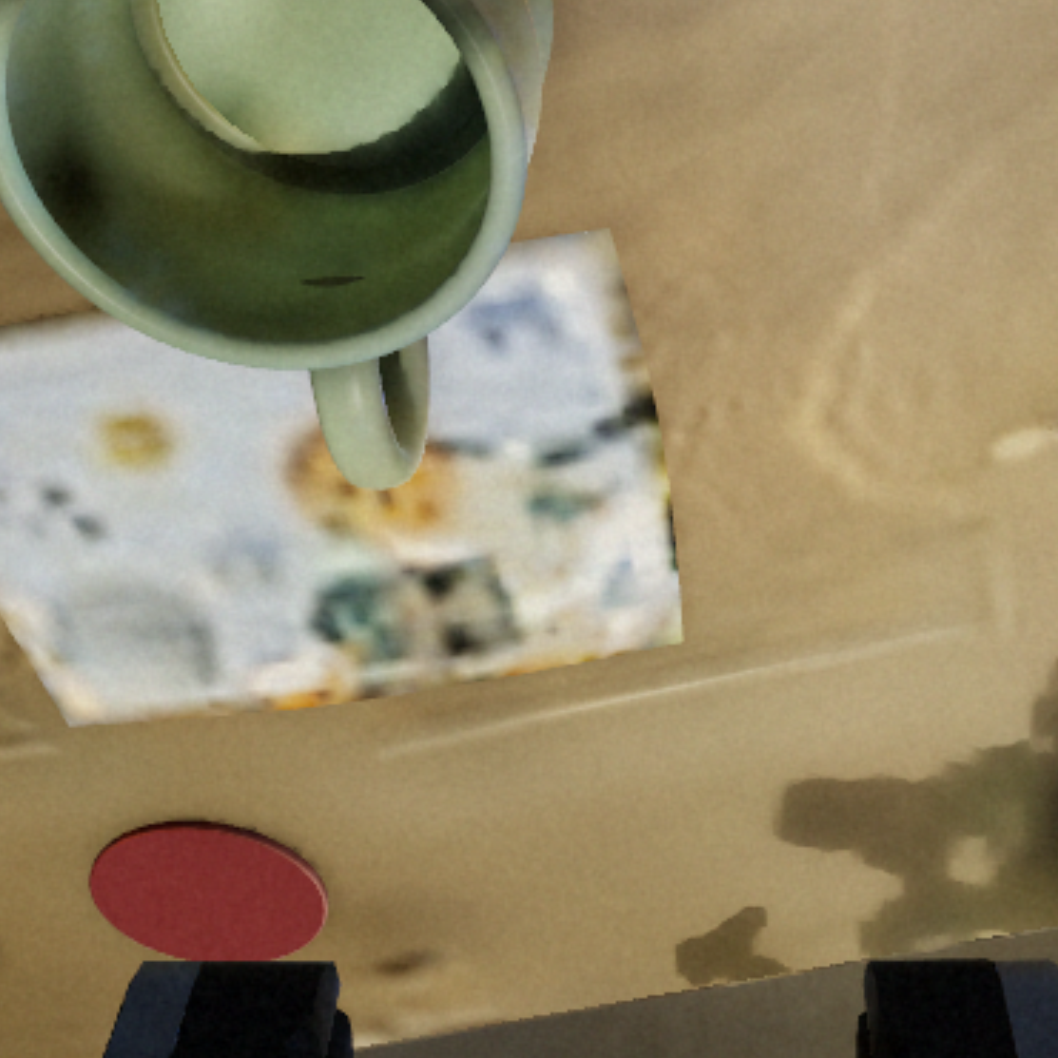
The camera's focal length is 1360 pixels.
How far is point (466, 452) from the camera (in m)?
0.392
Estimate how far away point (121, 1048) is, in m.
0.098
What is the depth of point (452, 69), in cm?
31.6
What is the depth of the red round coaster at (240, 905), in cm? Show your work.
Real size ~ 8.9 cm
Opposite edges: (91, 891), (327, 891)
Size in the image = 327 - 91 = 236 px
Depth = focal length * real size / size in the image = 1360 * 8.9 / 236 = 51.3 cm
